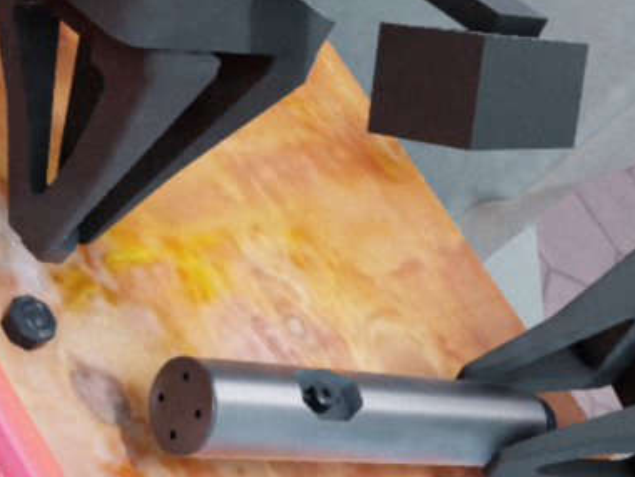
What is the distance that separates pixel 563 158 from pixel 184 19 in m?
0.386

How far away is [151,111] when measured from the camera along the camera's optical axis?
1.090 feet

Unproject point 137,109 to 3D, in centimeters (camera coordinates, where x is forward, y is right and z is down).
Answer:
(32.9, -4.0, -2.9)

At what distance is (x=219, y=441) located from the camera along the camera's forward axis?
1.233 ft

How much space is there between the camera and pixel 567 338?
1.540 ft

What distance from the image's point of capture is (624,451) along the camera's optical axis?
458mm

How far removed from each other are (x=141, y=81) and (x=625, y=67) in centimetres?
37.3

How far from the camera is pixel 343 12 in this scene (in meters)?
0.725

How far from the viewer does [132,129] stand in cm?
33.6

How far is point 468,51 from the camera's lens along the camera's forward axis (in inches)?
11.15

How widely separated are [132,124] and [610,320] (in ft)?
0.649

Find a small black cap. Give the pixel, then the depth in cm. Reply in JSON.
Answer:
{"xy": [27, 313], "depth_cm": 39.3}

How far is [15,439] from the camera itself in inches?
10.05

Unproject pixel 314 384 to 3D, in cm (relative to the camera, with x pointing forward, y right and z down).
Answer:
(40.4, -0.1, 3.9)

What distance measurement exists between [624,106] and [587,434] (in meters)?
0.242
